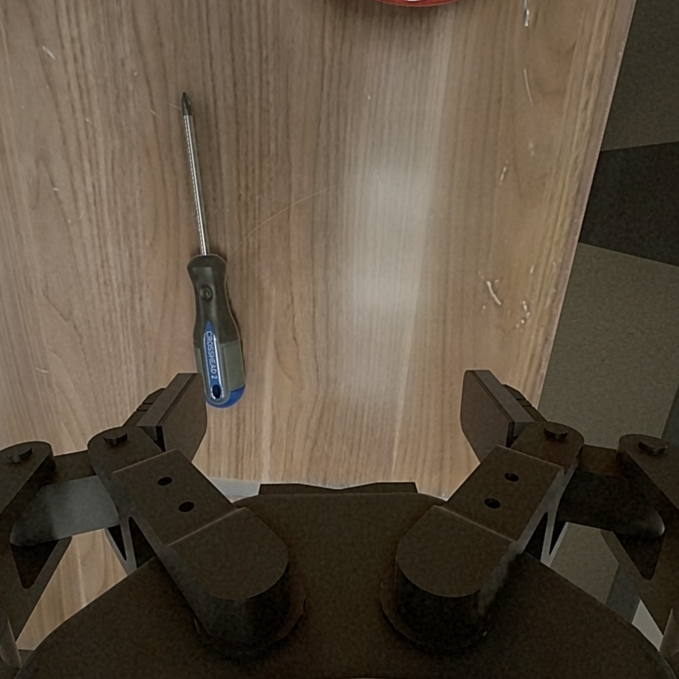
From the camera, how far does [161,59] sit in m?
0.284

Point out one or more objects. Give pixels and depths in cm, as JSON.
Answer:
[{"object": "screwdriver", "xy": [209, 333], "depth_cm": 31.0}]

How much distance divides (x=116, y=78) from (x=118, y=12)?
0.119 ft

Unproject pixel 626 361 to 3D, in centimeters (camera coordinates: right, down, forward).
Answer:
(83.1, 6.5, 131.6)

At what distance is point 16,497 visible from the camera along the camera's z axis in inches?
3.29

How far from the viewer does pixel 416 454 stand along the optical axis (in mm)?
380

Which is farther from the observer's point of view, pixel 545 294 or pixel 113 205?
pixel 545 294

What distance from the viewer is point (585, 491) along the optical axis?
0.330 ft

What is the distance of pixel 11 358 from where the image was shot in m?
0.351

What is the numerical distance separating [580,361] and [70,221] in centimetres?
134.7

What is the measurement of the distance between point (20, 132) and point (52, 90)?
3.7 cm

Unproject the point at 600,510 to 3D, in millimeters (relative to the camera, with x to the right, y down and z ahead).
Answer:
(58, 38, 101)

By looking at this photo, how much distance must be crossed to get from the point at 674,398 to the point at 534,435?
157.8 cm

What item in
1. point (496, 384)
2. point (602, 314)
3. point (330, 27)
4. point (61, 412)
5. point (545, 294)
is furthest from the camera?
point (602, 314)

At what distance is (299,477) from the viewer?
38.7cm

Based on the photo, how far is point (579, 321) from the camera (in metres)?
1.276

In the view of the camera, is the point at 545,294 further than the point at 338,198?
Yes

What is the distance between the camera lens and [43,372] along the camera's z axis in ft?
1.164
